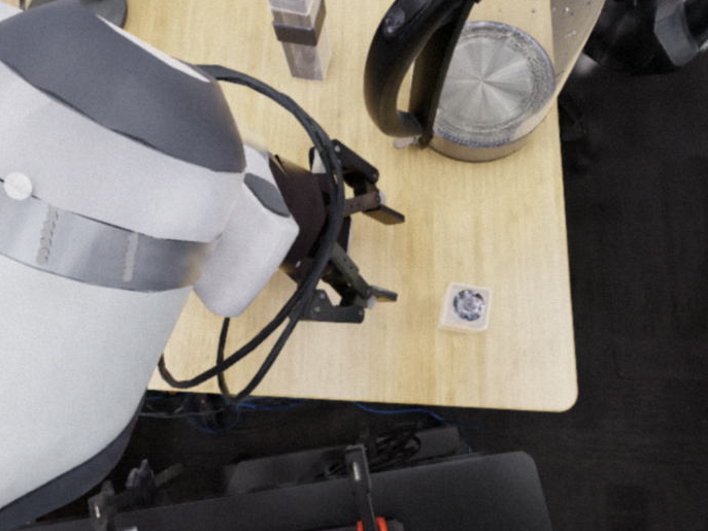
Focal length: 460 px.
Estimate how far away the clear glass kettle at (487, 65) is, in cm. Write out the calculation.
Real size: about 18.2 cm
Edges: (365, 65), (573, 65)
Size in pixels = 573 - 365 = 208 px
Distance = focal length * real size / size in pixels = 460 * 18.2 / 208 = 40.2 cm
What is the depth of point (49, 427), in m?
0.15
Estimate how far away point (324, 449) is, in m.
1.17
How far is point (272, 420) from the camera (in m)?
1.26
